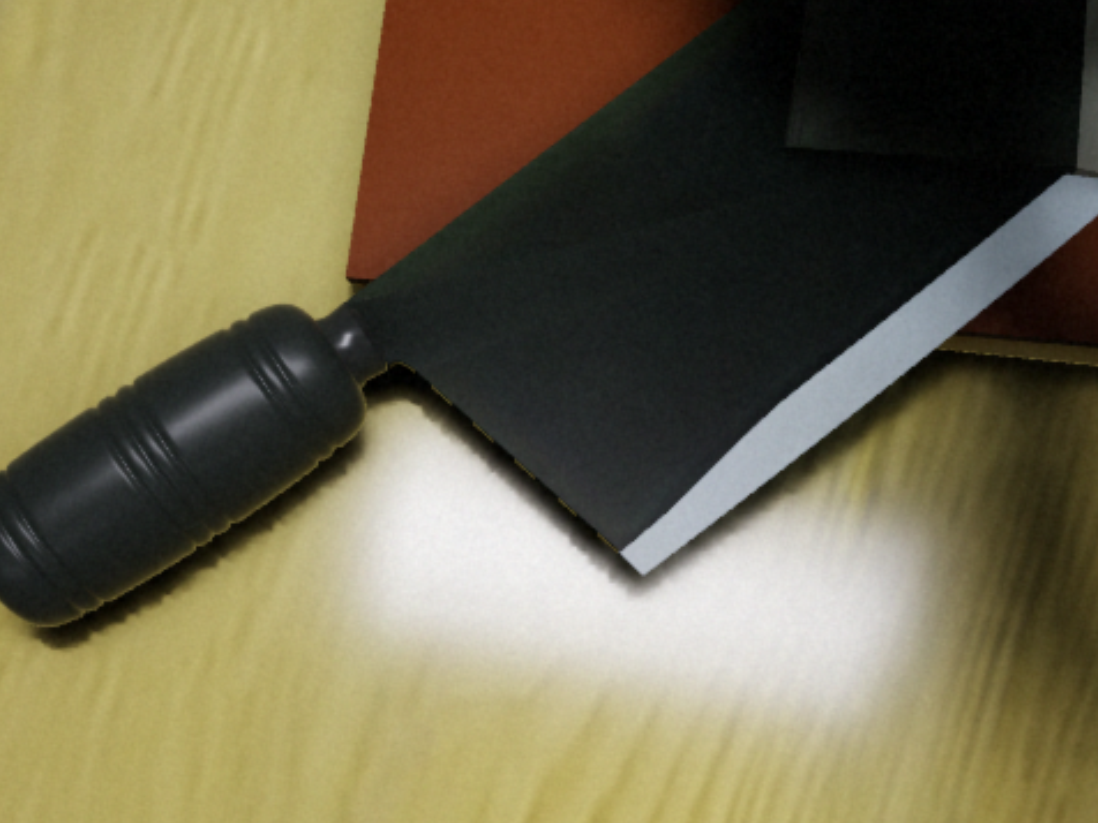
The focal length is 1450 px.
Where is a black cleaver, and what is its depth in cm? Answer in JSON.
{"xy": [672, 277], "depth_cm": 33.4}
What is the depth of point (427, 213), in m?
0.35
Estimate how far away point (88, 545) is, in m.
0.30
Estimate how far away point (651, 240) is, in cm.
33.6
